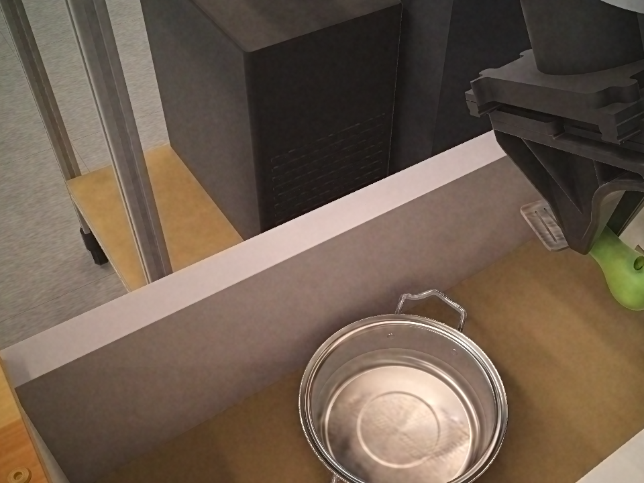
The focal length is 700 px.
(1) What is the distance between the camera and the point at (147, 229)?
A. 555 millimetres
B. 815 millimetres
Solution: A
(2) From the camera, how far is the spatula at (643, 278)?
A. 178 millimetres
B. 854 millimetres
C. 300 millimetres
D. 506 millimetres
Solution: C
(3) So how far away from us is the point at (86, 29) in this picture?
A. 654 millimetres
B. 419 millimetres
Solution: B
